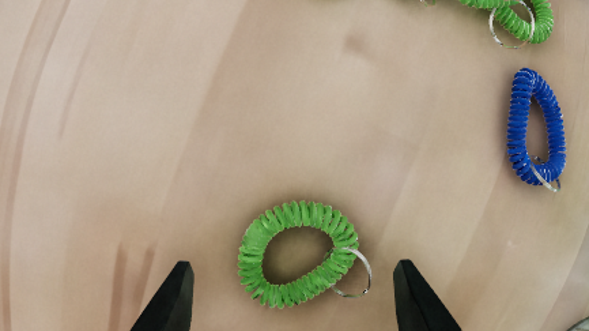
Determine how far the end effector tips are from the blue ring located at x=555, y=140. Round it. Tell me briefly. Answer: Close to 15 cm.
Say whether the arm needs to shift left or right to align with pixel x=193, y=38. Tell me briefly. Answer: Pretty sure it's left.
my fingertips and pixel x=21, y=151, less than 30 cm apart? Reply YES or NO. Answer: YES.
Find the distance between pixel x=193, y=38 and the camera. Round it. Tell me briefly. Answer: 13 cm.
